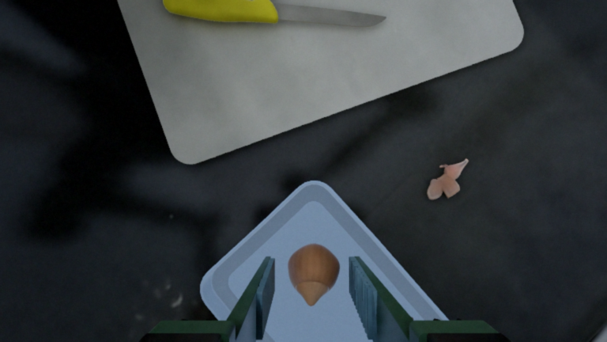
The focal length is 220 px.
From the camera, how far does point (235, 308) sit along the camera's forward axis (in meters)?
0.090

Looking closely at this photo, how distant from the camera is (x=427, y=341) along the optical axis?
0.066 meters

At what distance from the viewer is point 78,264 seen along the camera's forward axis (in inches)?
7.15

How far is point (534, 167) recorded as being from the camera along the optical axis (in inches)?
7.20

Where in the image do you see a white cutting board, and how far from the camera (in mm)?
(213,114), 180 mm

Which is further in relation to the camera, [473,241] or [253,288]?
[473,241]

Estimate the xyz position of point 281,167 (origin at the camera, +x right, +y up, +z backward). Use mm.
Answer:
(-18, 3, -183)

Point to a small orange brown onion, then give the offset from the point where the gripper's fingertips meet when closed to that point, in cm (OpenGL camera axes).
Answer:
(316, 275), offset (0.2, 0.5, 1.1)

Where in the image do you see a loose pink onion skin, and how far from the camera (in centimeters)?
(435, 188), 17.9 centimeters

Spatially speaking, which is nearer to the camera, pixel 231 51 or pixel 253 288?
pixel 253 288

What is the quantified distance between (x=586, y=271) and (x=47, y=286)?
0.448 m

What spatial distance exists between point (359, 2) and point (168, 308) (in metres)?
0.301

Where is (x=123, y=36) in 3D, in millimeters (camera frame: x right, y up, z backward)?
(-154, 115, -186)

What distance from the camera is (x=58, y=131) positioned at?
0.605 feet

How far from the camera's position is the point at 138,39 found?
0.181 meters

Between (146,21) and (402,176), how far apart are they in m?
0.251

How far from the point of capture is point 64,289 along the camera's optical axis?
18.1 cm

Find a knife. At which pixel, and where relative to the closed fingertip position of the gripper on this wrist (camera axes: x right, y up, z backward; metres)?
(273, 11), offset (-0.030, 0.199, -0.025)

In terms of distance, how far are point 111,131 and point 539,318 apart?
0.390 metres

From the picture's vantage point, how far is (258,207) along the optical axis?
182 mm
